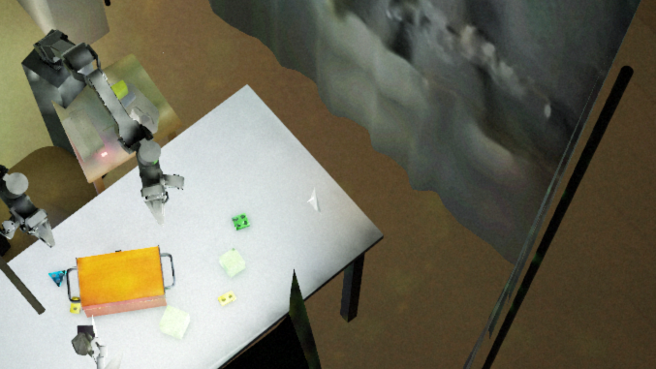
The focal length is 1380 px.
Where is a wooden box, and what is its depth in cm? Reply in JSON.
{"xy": [105, 275], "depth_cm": 362.8}
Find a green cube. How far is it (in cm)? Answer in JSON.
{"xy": [171, 326], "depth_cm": 361.1}
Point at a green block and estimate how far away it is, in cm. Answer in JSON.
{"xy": [238, 263], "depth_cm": 368.5}
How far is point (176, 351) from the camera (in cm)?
365.0
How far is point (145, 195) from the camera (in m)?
3.560
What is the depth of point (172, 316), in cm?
362.2
